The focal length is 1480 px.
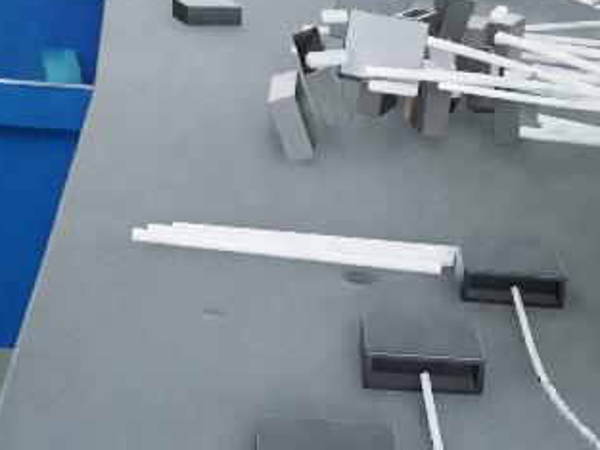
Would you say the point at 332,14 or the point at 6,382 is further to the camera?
the point at 332,14

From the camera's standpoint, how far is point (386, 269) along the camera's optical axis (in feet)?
1.444

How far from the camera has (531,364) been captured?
0.380 m

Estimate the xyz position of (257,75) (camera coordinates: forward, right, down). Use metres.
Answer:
(0.664, -0.019, -0.067)

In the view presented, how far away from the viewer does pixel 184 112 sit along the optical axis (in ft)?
1.948

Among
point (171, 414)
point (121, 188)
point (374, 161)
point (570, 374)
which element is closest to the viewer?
point (171, 414)

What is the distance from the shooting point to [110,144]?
0.542 meters

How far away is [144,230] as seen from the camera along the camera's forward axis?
1.461ft

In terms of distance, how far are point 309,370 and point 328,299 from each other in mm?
49

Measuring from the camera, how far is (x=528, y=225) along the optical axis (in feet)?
1.608

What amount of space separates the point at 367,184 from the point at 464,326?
0.495 ft

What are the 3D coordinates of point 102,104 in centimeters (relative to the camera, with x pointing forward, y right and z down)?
(59.5, -7.8, -4.8)

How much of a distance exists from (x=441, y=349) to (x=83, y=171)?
190mm

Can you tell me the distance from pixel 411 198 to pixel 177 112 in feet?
0.413

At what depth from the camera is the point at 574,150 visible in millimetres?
586

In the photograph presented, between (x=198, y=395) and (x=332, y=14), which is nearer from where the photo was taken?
(x=198, y=395)

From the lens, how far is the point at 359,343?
14.90 inches
